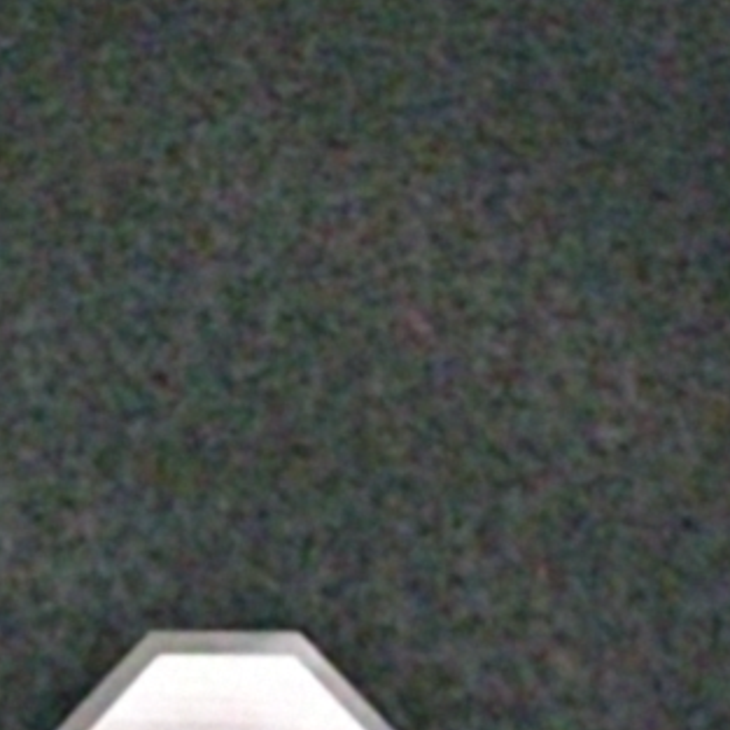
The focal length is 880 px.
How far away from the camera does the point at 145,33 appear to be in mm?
172

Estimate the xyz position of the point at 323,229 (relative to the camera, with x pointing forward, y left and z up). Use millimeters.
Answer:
(164, 9, 26)

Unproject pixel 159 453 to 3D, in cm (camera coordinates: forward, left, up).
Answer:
(14.4, 3.4, -1.4)

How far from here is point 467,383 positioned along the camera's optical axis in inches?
6.27

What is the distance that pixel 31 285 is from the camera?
14.9 cm

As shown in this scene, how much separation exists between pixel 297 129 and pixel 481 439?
0.068 m

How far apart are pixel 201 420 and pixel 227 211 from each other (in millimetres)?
41

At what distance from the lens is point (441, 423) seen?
0.156 metres

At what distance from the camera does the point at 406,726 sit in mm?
139

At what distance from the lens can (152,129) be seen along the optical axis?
0.165 metres

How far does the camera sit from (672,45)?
19.6cm

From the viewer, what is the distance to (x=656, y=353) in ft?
0.553

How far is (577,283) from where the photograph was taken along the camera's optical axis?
17.0cm

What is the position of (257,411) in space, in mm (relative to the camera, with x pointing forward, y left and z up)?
(150, 19, -7)

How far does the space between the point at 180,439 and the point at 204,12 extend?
93mm
